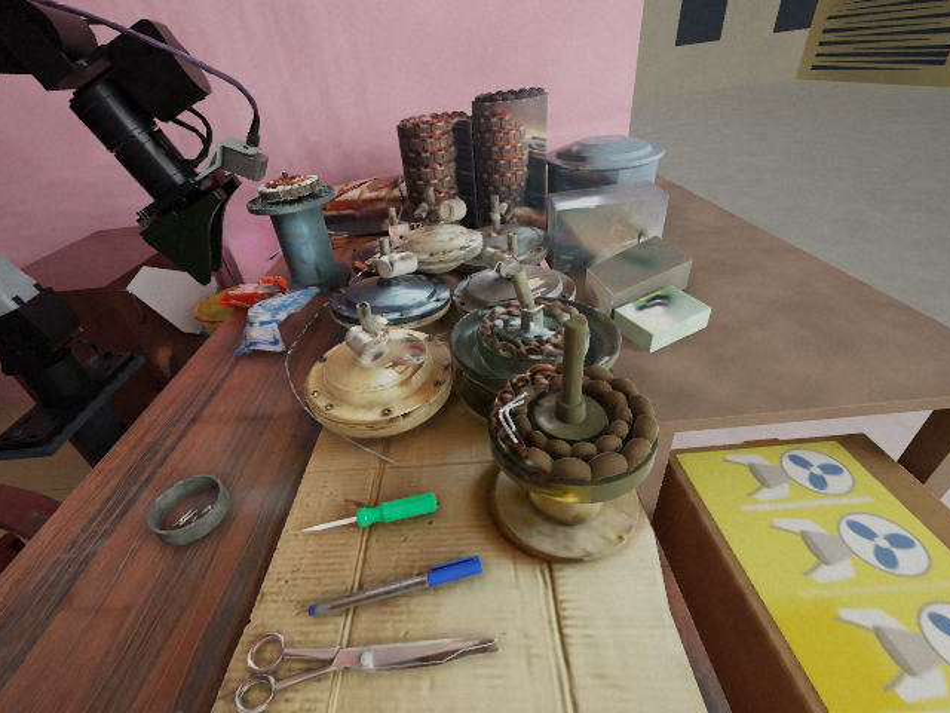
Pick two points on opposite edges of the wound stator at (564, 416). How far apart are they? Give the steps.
Physical span ≈ 12.7 cm
Edge pixels: (522, 374), (635, 487)
Span in pixels = √((635 − 522)² + (487 − 374)²) = 160 px
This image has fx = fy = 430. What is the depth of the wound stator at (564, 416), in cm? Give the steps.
Distance from the camera = focal length × physical span / span in pixels = 430 × 12.7 / 160 = 34.1 cm
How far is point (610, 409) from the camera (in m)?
0.353
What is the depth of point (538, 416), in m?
0.347
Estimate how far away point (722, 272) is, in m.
0.739
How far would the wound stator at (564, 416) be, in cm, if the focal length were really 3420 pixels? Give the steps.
Distance from the camera = focal length × physical span / span in pixels = 3420 × 12.7 / 160 = 271.5 cm
